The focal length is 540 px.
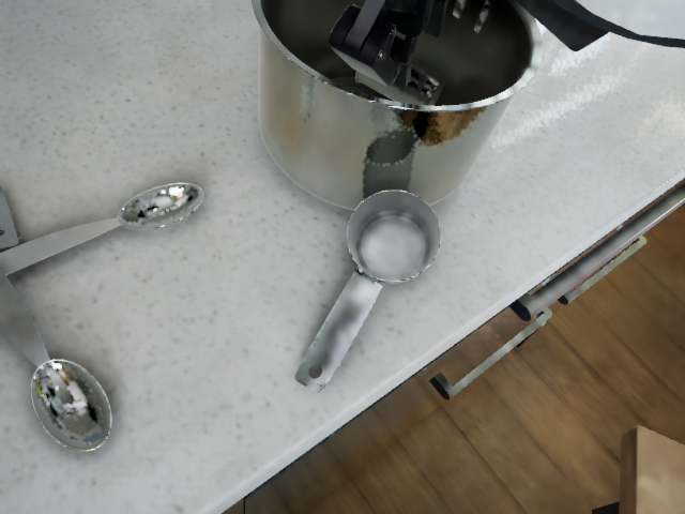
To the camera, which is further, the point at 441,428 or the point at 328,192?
the point at 441,428

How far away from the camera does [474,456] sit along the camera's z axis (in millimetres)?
1204

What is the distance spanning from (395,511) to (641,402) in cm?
70.2

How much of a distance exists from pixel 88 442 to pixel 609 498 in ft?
4.18

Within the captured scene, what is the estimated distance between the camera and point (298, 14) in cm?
37.2

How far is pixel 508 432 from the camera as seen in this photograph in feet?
4.09

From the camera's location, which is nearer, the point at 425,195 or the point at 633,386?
the point at 425,195

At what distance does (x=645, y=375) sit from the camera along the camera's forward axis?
1.39 m

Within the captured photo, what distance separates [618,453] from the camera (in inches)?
49.68

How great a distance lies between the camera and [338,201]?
33.8 cm

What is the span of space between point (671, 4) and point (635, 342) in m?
1.57

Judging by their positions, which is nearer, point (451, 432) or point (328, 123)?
point (328, 123)

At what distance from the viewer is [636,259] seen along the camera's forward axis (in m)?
1.60

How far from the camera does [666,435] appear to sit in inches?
51.47

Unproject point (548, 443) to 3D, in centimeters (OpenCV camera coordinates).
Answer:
(48.0, 43.5, 124.8)

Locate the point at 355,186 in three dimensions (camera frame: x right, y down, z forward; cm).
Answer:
(0.8, -4.2, 32.3)

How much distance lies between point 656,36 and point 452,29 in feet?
1.04
